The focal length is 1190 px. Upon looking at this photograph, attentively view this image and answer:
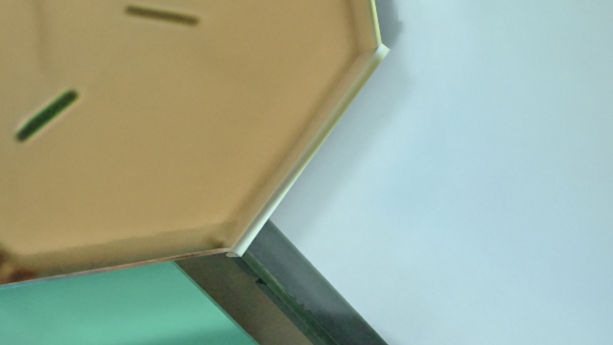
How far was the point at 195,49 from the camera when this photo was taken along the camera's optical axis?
63.3 cm

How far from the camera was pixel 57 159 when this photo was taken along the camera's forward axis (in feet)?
2.019

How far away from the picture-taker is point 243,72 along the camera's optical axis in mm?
637

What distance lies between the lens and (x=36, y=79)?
61.6cm

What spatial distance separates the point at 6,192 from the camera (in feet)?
2.000

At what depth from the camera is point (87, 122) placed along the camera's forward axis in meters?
0.620

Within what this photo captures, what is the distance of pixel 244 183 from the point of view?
24.94 inches

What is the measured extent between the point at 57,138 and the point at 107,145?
0.087 ft

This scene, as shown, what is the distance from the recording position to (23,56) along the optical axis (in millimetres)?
615

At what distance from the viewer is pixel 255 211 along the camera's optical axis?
60.8cm

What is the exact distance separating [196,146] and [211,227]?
0.143 feet

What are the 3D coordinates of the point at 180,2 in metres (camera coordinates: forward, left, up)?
(0.632, 0.067, 0.091)

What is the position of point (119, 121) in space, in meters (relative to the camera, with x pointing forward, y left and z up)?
(0.623, 0.099, 0.027)

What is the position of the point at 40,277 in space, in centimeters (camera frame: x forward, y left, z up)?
(61.1, 13.7, -5.5)
